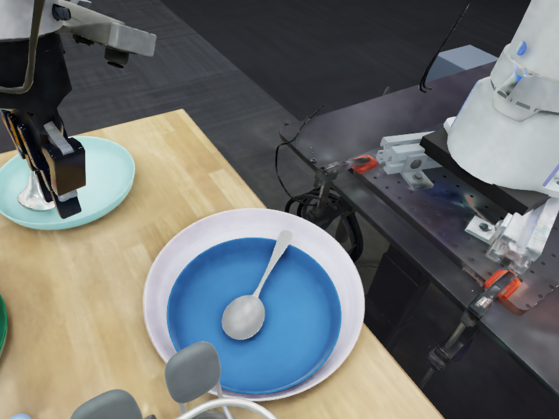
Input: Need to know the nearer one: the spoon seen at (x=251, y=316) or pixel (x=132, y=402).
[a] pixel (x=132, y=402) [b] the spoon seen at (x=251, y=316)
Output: [a] pixel (x=132, y=402)
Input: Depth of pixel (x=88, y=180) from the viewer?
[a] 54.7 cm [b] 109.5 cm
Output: [a] 54.7 cm
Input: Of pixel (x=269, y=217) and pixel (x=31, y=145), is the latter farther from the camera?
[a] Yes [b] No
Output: [b] No
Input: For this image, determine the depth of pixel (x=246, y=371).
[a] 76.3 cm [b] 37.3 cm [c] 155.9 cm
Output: [b] 37.3 cm
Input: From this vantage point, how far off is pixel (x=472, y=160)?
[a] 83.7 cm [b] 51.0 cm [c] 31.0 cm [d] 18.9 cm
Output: [b] 51.0 cm
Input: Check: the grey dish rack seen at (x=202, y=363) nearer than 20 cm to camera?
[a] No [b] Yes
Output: [a] No
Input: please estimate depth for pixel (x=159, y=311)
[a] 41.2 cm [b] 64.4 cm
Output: [a] 41.2 cm
